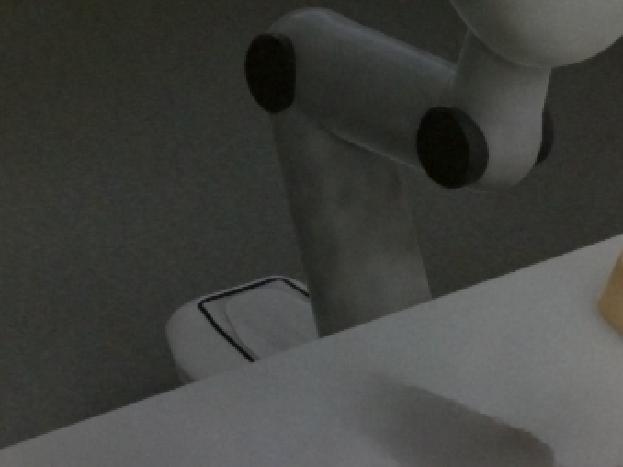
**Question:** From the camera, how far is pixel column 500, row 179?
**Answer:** 1.73 m.

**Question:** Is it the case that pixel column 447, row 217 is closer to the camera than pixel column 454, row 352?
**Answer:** No.

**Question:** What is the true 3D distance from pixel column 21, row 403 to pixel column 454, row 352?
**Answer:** 1.20 m.

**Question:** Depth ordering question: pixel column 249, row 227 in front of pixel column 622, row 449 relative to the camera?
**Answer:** No.

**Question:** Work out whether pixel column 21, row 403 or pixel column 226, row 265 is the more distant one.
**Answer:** Pixel column 226, row 265.

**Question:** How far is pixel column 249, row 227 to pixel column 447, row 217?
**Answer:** 0.47 m.

